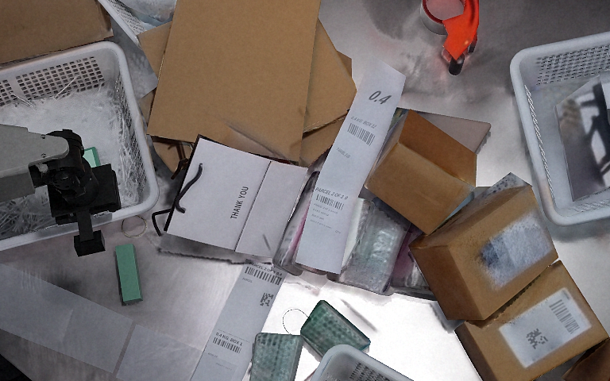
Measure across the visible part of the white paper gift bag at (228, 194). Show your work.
Physical size ≈ 16.7 cm
Edge pixels: (213, 245), (242, 150)
Size in pixels = √((242 - 213)² + (245 - 150)²) = 99 px
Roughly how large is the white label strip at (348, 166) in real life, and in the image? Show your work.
Physical size ≈ 37.5 cm
Edge pixels: (314, 268), (384, 62)
Size in pixels = √((384 - 314)² + (268 - 62)²) = 218 px
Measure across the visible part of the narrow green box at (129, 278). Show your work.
Physical size ≈ 10.0 cm
Edge pixels: (124, 244), (133, 302)
Size in pixels = √((133 - 124)² + (302 - 244)²) = 59 px
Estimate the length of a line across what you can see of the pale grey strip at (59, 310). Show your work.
Physical size ≈ 10.2 cm
Edge pixels: (45, 346), (67, 290)
Size in pixels = √((67 - 45)² + (346 - 290)²) = 60 px
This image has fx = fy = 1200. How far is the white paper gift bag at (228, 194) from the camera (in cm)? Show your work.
Depth = focal length · physical size / size in pixels = 1200 · 16.7 / 99 = 202.4 cm
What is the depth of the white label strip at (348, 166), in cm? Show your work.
Depth = focal length · physical size / size in pixels = 1200 · 37.5 / 218 = 206.4 cm
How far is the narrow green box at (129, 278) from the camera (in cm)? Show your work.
Depth = focal length · physical size / size in pixels = 1200 · 10.0 / 59 = 203.4 cm
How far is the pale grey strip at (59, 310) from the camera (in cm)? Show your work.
Depth = focal length · physical size / size in pixels = 1200 · 10.2 / 60 = 204.0 cm
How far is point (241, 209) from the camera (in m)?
1.975
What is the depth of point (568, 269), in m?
2.049
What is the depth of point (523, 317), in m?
1.923
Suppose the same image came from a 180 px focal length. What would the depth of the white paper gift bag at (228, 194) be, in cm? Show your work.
Depth = focal length · physical size / size in pixels = 180 · 16.7 / 99 = 30.4 cm
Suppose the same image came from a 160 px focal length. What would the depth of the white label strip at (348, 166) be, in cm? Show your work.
Depth = focal length · physical size / size in pixels = 160 · 37.5 / 218 = 27.5 cm
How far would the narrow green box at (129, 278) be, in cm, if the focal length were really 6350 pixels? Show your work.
Depth = focal length · physical size / size in pixels = 6350 · 10.0 / 59 = 1076.3 cm
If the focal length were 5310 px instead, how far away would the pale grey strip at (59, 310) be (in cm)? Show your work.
Depth = focal length · physical size / size in pixels = 5310 · 10.2 / 60 = 902.7 cm
